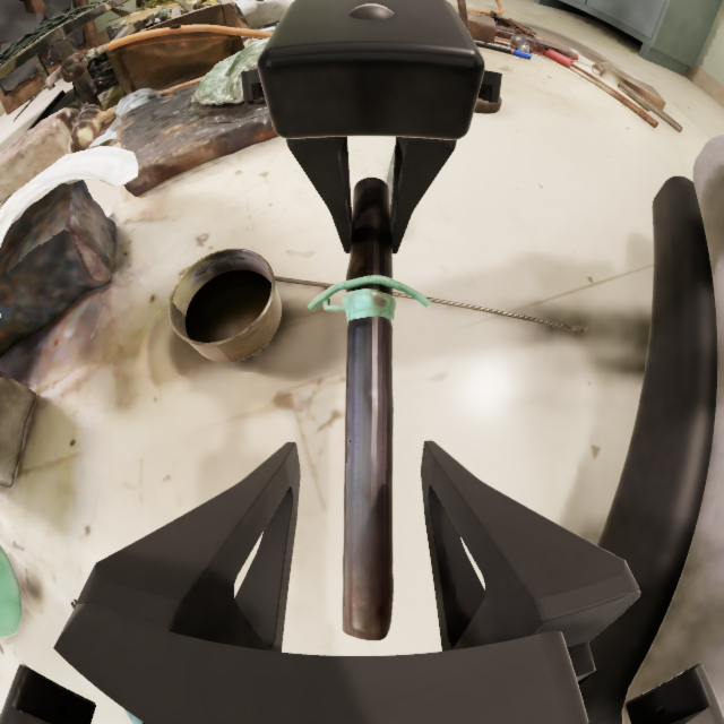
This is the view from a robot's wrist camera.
Which one is more in the foreground, the small round pot at x=235, y=321 or the black tube at x=372, y=251? Answer: The black tube
So how far away from us is the white mold shell at x=115, y=169 in this picture? A rough figure will do. Answer: ~24 centimeters
Can you tell how much farther the camera is from the spot at pixel x=404, y=322 than from the spot at pixel x=312, y=526? A rough figure will do. Answer: ~6 centimeters
What's the range from the camera to the spot at pixel x=282, y=520? A rough figure will do. Answer: ~9 centimeters
In this picture, how far from the camera is the spot at pixel x=316, y=490? A rough figure will do. Answer: ~22 centimeters
Next, the distance between the white mold shell at x=115, y=169 and the spot at pixel x=316, y=490. A rough figure will do. Answer: ~33 centimeters
